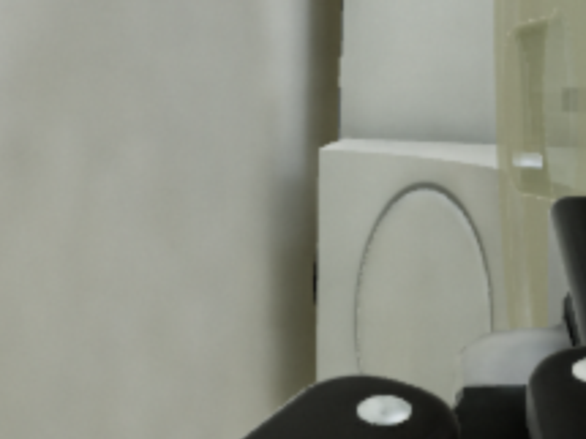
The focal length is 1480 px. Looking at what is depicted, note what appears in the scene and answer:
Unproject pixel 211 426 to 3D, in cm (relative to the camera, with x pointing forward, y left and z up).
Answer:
(35.7, 1.9, -4.9)

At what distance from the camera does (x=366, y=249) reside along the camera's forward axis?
15.70 inches

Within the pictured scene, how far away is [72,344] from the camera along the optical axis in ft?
0.870

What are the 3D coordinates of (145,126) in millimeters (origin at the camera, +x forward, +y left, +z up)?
(298, 29, 19)

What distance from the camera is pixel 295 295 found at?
44.1 centimetres

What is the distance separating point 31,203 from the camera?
244mm

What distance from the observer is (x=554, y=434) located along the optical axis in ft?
0.375

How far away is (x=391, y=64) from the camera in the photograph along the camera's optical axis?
42.8 cm

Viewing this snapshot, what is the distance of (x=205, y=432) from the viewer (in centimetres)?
35.3

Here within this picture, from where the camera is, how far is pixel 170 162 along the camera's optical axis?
31.5cm

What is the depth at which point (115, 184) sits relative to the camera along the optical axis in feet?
0.927
